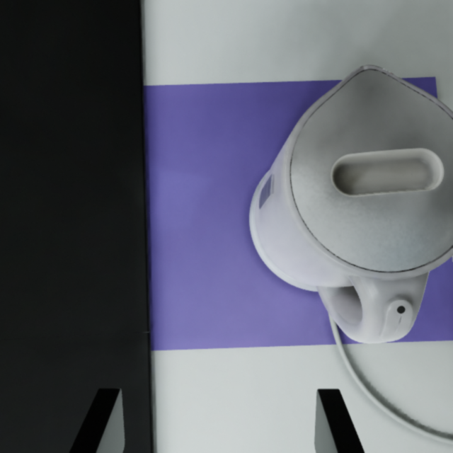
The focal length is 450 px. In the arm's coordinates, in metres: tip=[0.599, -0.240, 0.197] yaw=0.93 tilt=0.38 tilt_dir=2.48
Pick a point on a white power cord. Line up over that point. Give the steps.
White power cord: pixel (345, 360)
Going straight down, the gripper lands at: (222, 328)
Offset right in the image ≈ 0.114 m
Offset up in the image ≈ -0.029 m
Image right, in the arm's axes = (cos(yaw), sin(yaw)) = (cos(0.93), sin(0.93)) = (0.598, 0.802)
Image up, in the arm's axes = (-sin(yaw), cos(yaw)) = (-0.802, 0.598)
Move = offset right × image right + offset up × image up = 0.114 × (0.598, 0.802) + (-0.029) × (-0.802, 0.598) = (0.091, 0.074) m
Target = tip + move = (0.599, -0.240) + (0.091, 0.074) = (0.690, -0.166) m
Distance to move = √(0.091² + 0.074²) = 0.117 m
Lined up before the move (within 0.02 m)? 0.117 ≥ 0.02, so no
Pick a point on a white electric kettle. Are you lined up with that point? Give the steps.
White electric kettle: pixel (343, 175)
Going straight down, the gripper lands at: (222, 328)
Offset right in the image ≈ 0.074 m
Offset up in the image ≈ 0.105 m
Image right, in the arm's axes = (cos(yaw), sin(yaw)) = (cos(0.93), sin(0.93)) = (0.598, 0.802)
Image up, in the arm's axes = (-sin(yaw), cos(yaw)) = (-0.802, 0.598)
Move = offset right × image right + offset up × image up = 0.074 × (0.598, 0.802) + 0.105 × (-0.802, 0.598) = (-0.040, 0.122) m
Target = tip + move = (0.599, -0.240) + (-0.040, 0.122) = (0.559, -0.118) m
Distance to move = √((-0.040)² + 0.122²) = 0.128 m
Lined up (within 0.02 m)? 0.128 ≥ 0.02, so no
